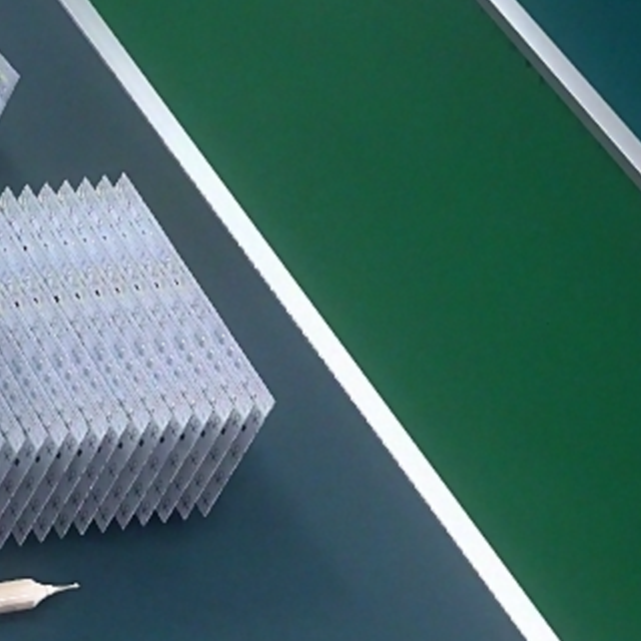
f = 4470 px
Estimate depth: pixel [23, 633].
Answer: 3.76 metres
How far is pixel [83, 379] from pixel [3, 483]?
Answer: 0.13 metres
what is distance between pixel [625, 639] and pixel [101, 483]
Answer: 0.47 metres
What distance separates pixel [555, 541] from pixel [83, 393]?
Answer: 0.46 metres
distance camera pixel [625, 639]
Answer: 3.88 metres
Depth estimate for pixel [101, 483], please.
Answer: 3.85 metres
